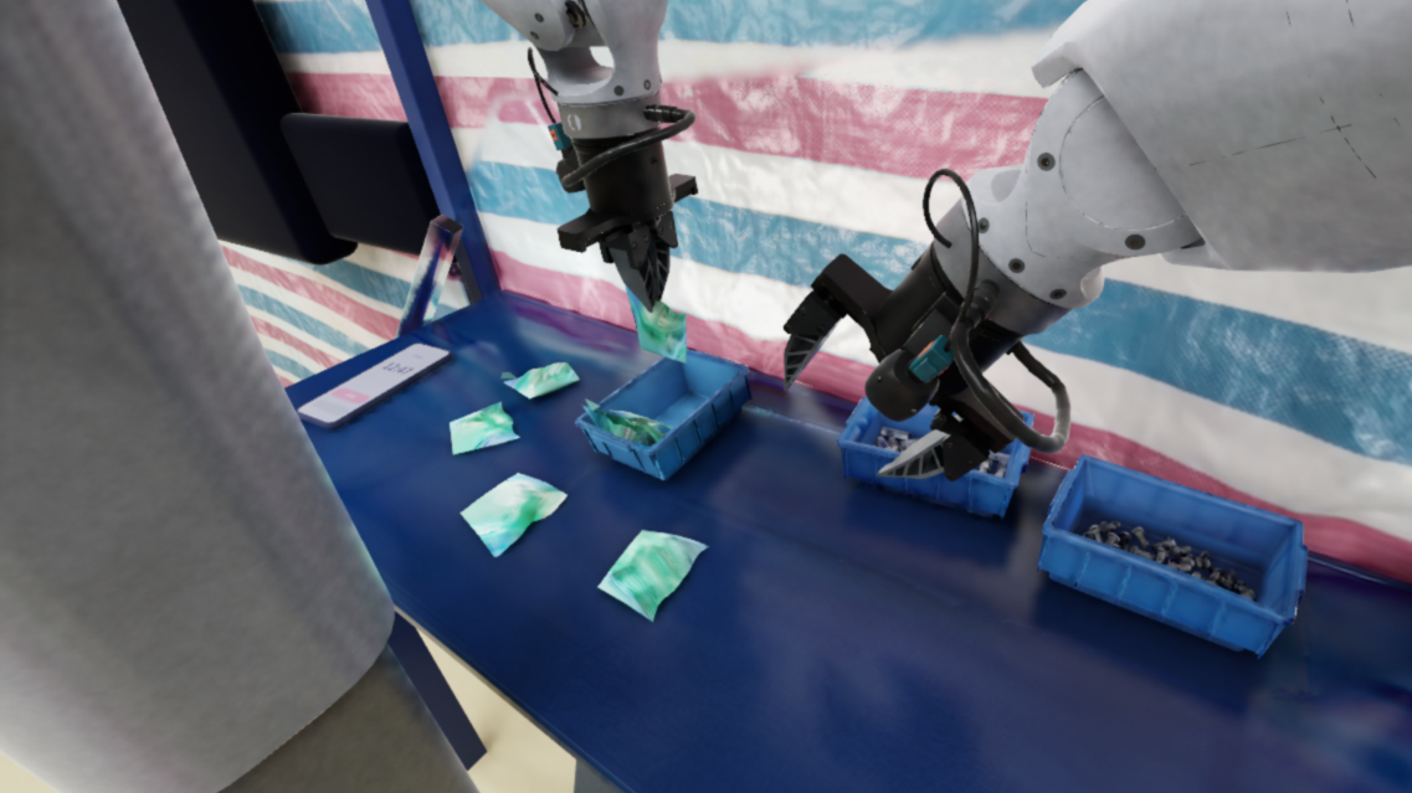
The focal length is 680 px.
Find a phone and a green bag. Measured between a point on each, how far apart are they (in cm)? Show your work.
Phone: pixel (340, 406), depth ≈ 74.4 cm
Green bag: pixel (661, 564), depth ≈ 51.6 cm
Gap in the image plane ≈ 41.1 cm
Depth gap = 74.4 − 51.6 = 22.8 cm
Total distance = √(gap in the image plane² + depth gap²) = √(41.1² + 22.8²) = 47.0 cm
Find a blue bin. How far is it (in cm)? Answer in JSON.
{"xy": [1262, 534], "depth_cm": 47.3}
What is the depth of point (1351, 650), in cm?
42.9
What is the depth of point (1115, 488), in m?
0.52
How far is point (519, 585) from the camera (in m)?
0.52
